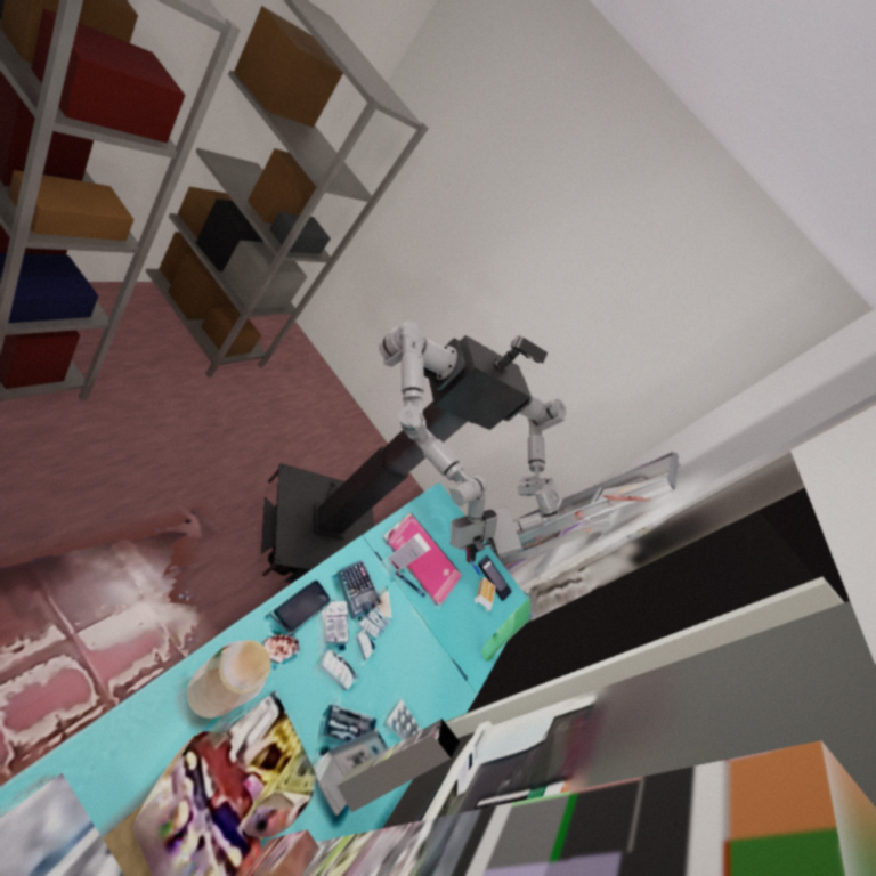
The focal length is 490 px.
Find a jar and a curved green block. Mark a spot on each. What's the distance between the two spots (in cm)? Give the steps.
Jar: pixel (202, 690), depth ~ 98.1 cm
Curved green block: pixel (511, 624), depth ~ 157.2 cm
Difference in the image plane ~ 70.9 cm
Depth difference = 157.2 - 98.1 = 59.1 cm
Straight-line distance = sqrt(difference in the image plane**2 + depth difference**2) = sqrt(70.9**2 + 59.1**2) = 92.3 cm
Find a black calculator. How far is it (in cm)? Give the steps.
Position in the image: (358, 585)
Edge pixels: (347, 565), (366, 611)
Span in pixels = sqrt((366 - 347)**2 + (611 - 565)**2) = 50 px
True span ~ 14.3 cm
Depth = focal length * true span / span in pixels = 490 * 14.3 / 50 = 140.1 cm
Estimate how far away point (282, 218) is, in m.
2.485
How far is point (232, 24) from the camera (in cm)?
141.8
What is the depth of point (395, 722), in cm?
129.9
